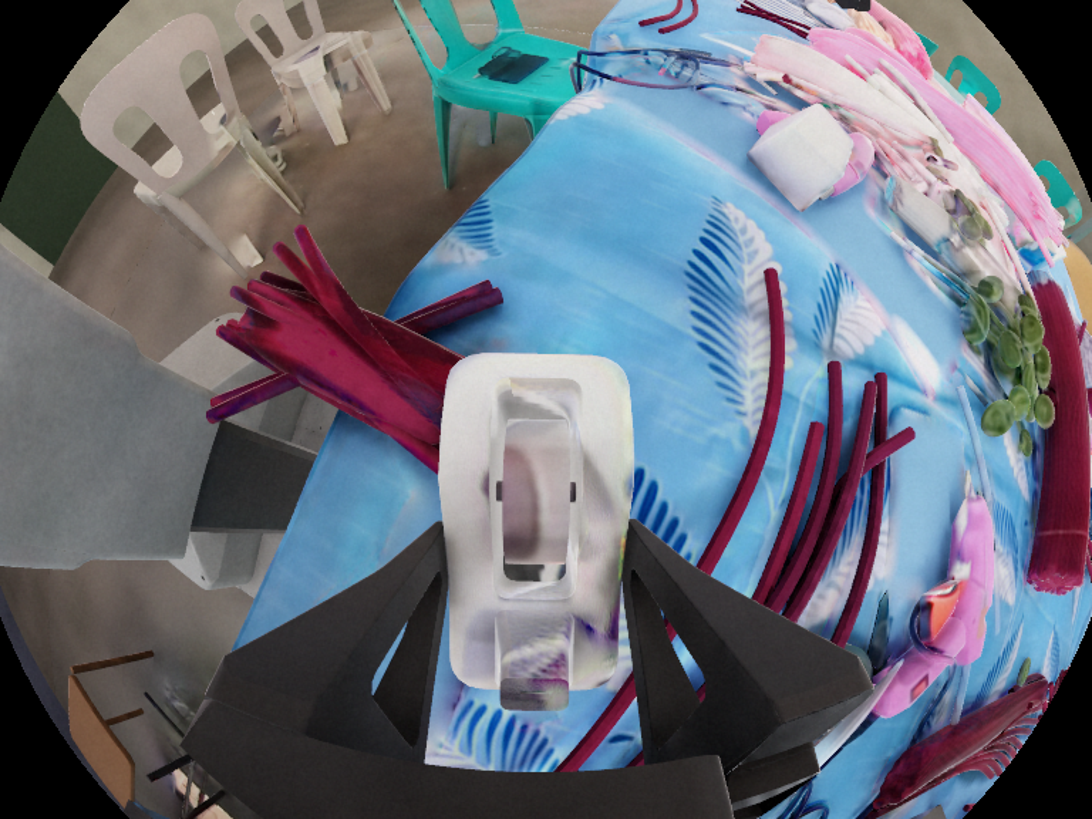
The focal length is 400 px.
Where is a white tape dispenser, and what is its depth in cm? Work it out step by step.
Pixel: (552, 590)
Endpoints: (443, 531), (627, 531)
Span in the image = 627 - 443 = 184 px
Physical span ≈ 4.9 cm
Depth = focal length * physical span / span in the image = 400 * 4.9 / 184 = 10.7 cm
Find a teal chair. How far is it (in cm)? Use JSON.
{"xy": [553, 86], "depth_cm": 71.0}
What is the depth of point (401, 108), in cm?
123.3
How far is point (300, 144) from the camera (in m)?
1.192
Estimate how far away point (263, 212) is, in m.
1.087
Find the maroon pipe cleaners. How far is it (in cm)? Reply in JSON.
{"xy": [855, 592], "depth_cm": 12.3}
